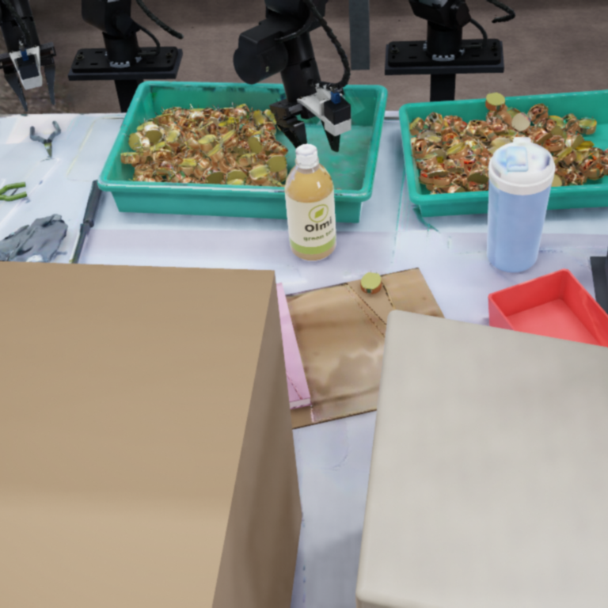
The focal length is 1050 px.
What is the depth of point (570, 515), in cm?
83.2
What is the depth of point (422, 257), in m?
1.56
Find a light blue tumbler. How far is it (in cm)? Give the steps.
Pixel: (505, 214)
Endpoints: (487, 224), (542, 228)
Size in the image = √((542 - 487)² + (228 - 224)²) = 55 px
Actual size ≈ 7.5 cm
Distance = focal length · actual size / size in the image = 1050 · 7.5 / 55 = 143.2 cm
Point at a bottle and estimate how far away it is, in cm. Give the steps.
Pixel: (317, 237)
Endpoints: (286, 214), (334, 210)
Size in the image = √((334 - 286)² + (214 - 210)²) = 48 px
Actual size ≈ 7.0 cm
Distance = focal length · actual size / size in the image = 1050 · 7.0 / 48 = 153.1 cm
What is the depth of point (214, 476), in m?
0.82
